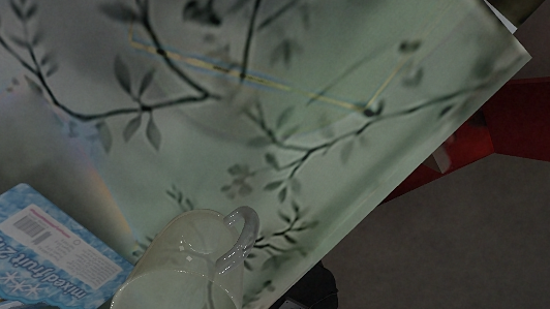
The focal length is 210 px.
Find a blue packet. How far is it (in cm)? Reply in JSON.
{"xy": [55, 248], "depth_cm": 19.7}
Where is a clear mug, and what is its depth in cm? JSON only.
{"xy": [190, 282], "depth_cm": 20.7}
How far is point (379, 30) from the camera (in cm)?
17.6
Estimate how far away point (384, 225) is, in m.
1.08
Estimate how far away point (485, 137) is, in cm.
48.2
